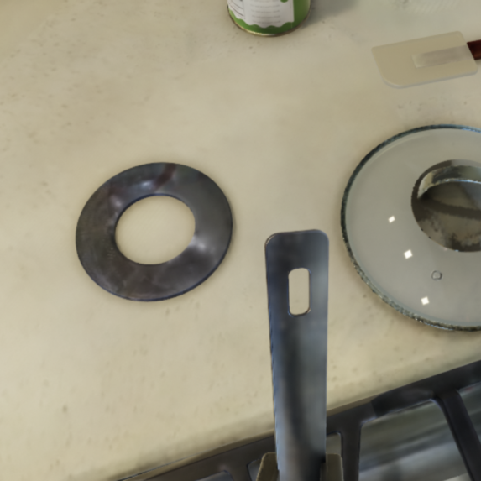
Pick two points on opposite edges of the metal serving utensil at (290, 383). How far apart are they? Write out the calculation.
Actual size: about 1.8 cm
Edge pixels: (271, 383), (326, 383)
Size in pixels = 326 - 271 = 55 px
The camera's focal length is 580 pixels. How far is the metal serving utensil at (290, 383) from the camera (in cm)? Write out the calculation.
Depth = focal length * actual size / size in pixels = 580 * 1.8 / 55 = 19.0 cm
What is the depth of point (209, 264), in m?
0.422
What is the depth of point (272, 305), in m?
0.169
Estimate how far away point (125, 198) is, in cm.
44.3
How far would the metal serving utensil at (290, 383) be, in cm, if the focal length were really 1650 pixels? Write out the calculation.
Depth = focal length * actual size / size in pixels = 1650 * 1.8 / 55 = 54.0 cm
